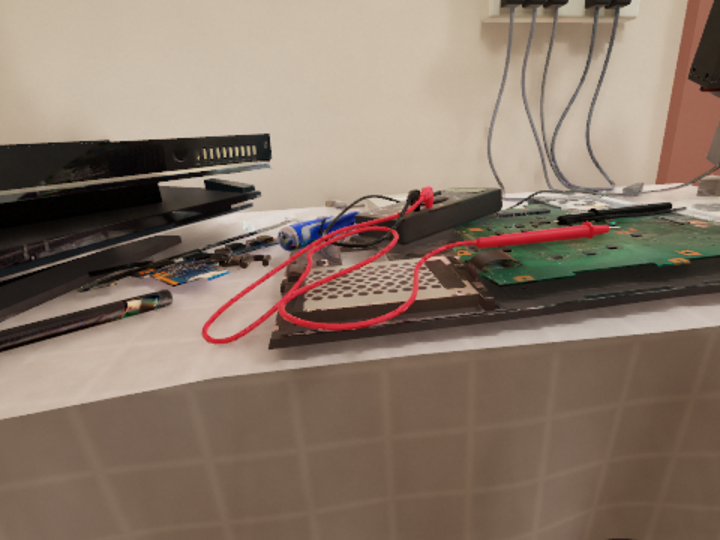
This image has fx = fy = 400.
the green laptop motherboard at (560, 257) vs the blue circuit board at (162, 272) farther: the blue circuit board
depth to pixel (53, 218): 31.2 cm
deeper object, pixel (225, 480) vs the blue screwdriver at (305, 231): the blue screwdriver at (305, 231)
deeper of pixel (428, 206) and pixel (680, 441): pixel (428, 206)
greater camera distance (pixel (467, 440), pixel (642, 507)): pixel (642, 507)
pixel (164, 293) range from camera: 26.8 cm
